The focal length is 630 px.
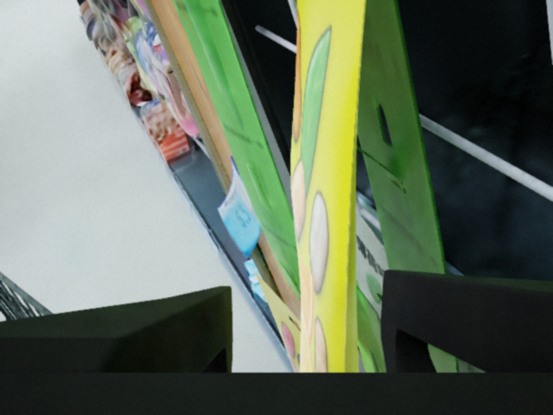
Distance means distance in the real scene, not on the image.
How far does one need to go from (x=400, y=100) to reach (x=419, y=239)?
0.160ft

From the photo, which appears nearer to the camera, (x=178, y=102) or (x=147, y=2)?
(x=147, y=2)

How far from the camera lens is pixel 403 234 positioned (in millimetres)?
200

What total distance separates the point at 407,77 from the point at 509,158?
15.4 centimetres

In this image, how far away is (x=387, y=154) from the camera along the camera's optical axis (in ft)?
0.602

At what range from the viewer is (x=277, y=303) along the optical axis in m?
0.376

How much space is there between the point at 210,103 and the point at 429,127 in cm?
18.2

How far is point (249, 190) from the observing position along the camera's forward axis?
0.329 metres

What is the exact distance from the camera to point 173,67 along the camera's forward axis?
374mm

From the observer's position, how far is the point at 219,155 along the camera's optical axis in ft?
1.325

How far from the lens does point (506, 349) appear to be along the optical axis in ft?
0.210

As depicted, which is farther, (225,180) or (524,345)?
(225,180)

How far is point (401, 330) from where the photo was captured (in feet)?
0.361

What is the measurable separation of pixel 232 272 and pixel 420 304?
1566 mm

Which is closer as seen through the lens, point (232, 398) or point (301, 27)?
point (232, 398)

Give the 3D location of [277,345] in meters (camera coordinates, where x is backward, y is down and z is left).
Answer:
(-1.384, 0.302, -0.003)

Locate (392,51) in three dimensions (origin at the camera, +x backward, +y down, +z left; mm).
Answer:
(-148, -37, -27)

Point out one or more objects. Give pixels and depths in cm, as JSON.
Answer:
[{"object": "green display strip", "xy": [266, 191], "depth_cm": 30.5}, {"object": "yellow packet", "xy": [281, 310], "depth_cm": 37.9}]
